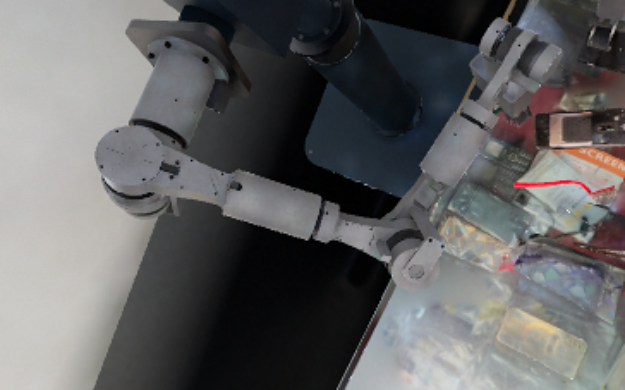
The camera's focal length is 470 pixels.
How far from the camera would you say the opened smartphone at pixel (612, 129) is?
[A] 0.44 meters
[B] 0.84 meters
[C] 0.23 meters
=> B
In terms of depth, which comes first from the camera: the red brush at pixel (606, 195) or point (150, 9)?
[A] point (150, 9)
[B] the red brush at pixel (606, 195)
=> B
Quick sanity check: point (308, 115) more than 1 meter out from the camera?
[A] Yes
[B] No
=> A
